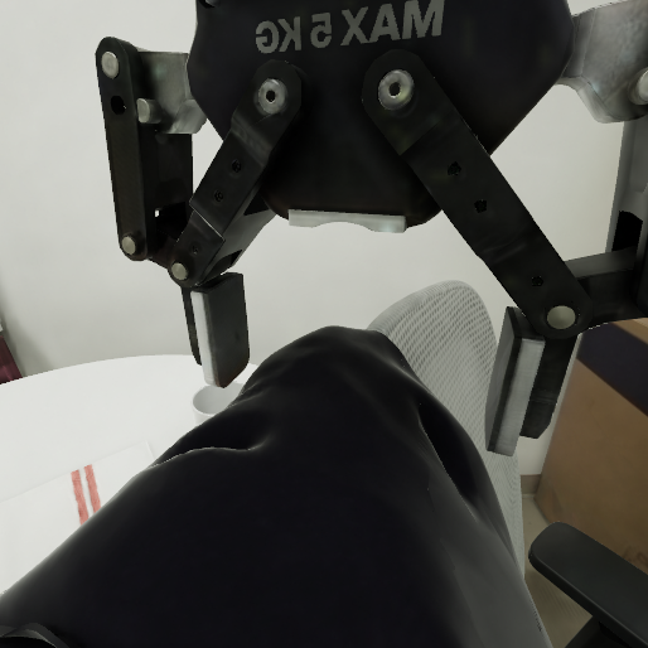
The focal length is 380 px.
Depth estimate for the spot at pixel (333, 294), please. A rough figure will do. ~104 cm
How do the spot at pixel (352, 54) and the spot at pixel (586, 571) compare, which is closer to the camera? The spot at pixel (352, 54)
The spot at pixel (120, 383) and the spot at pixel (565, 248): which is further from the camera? The spot at pixel (565, 248)
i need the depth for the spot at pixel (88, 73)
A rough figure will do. ~79 cm
